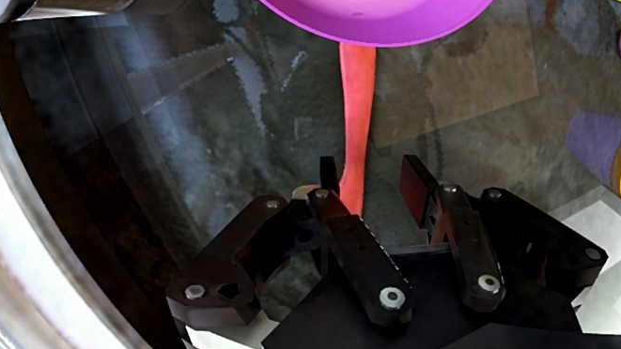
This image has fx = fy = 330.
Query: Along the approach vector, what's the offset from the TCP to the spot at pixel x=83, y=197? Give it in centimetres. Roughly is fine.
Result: Looks like 2 centimetres.
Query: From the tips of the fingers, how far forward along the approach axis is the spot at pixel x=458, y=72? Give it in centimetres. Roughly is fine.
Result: 2 centimetres or so.
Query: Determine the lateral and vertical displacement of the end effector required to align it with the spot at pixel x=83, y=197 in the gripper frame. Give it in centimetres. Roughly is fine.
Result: Move the gripper 19 centimetres left and 3 centimetres down.
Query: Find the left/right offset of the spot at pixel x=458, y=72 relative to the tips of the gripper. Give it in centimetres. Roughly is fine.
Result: 6 centimetres right or so.
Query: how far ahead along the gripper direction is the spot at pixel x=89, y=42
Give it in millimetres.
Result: Around 20 millimetres to go.
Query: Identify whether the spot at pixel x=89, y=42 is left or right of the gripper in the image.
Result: It's left for the spot at pixel x=89, y=42.
